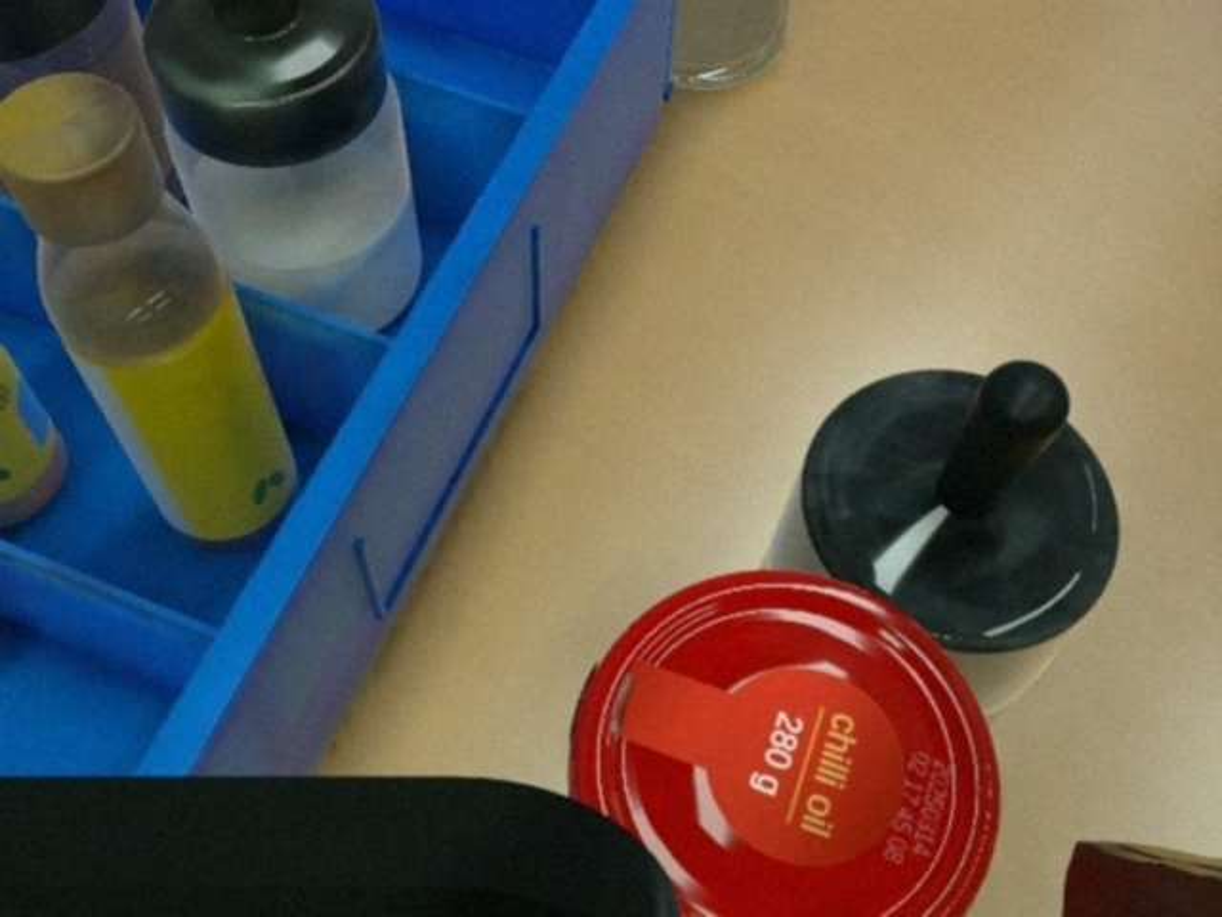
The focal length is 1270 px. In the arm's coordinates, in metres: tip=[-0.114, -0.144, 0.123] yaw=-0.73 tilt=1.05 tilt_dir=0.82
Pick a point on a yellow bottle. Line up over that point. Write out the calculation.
Yellow bottle: at (195, 344)
Where the gripper would land: (662, 910)
Offset right in the picture ~ -0.095 m
Offset up in the picture ~ 0.119 m
Picture right, in the arm's axes = (cos(yaw), sin(yaw)) = (cos(-0.73), sin(-0.73)) = (0.745, -0.667)
Picture up, in the arm's axes = (-sin(yaw), cos(yaw)) = (0.667, 0.745)
Move = offset right * picture right + offset up * picture up = -0.095 * (0.745, -0.667) + 0.119 * (0.667, 0.745) = (0.009, 0.152) m
New position = tip + move = (-0.114, -0.144) + (0.009, 0.152) = (-0.105, 0.008) m
Length of the move = sqrt(0.009**2 + 0.152**2) = 0.152 m
Lined up before moving (within 0.02 m)? 0.152 >= 0.02, so no
